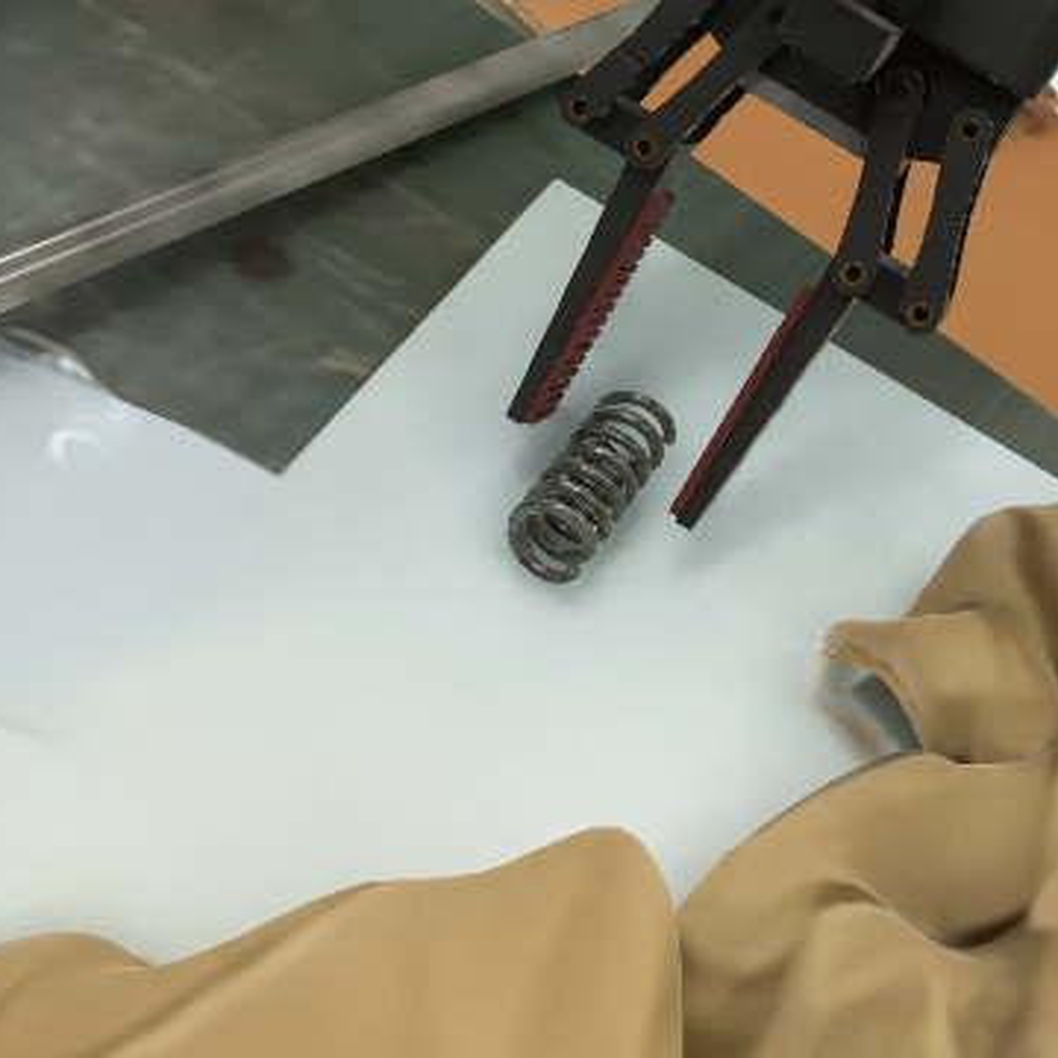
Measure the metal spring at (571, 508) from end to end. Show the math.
Actual size ≈ 6.0 cm
Edges: (526, 570), (651, 399)
Apparent size = sqrt((651 - 526)^2 + (570 - 399)^2) = 212 px
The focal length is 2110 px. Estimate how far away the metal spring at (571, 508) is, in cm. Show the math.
Distance = focal length * actual size / apparent size = 2110 * 6.0 / 212 = 59.7 cm
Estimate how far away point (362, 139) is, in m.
0.616
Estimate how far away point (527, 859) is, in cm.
41.9
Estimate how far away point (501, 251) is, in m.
0.631
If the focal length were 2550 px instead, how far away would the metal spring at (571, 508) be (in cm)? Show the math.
Distance = focal length * actual size / apparent size = 2550 * 6.0 / 212 = 72.2 cm
